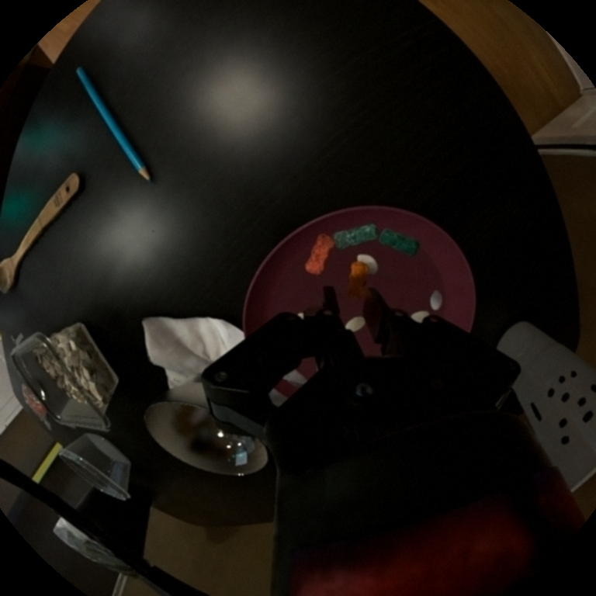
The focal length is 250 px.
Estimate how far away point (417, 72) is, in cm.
11.5
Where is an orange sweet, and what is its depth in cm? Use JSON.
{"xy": [360, 279], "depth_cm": 17.3}
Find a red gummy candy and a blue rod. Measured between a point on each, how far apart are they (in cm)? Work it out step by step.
Red gummy candy: at (313, 264), depth ≈ 17.2 cm
Blue rod: at (126, 148), depth ≈ 14.0 cm
Offset across the image ≈ 17.2 cm
Depth offset = 17.2 − 14.0 = 3.2 cm
Total distance = √(offset across the image² + depth offset²) = √(17.2² + 3.2²) = 17.5 cm
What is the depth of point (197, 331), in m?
0.21
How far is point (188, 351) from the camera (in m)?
0.22
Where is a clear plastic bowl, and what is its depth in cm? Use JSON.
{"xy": [97, 457], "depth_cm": 29.2}
